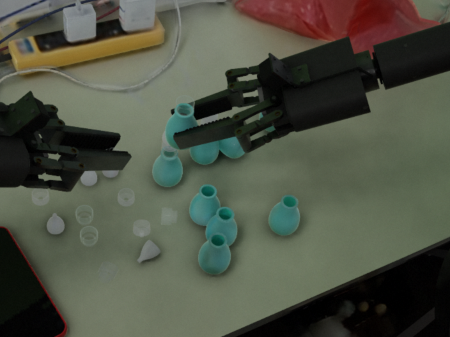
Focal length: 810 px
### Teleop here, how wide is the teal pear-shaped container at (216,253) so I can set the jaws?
Probably around 3.6 cm.

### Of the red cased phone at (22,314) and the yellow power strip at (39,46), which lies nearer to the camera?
Looks like the red cased phone.

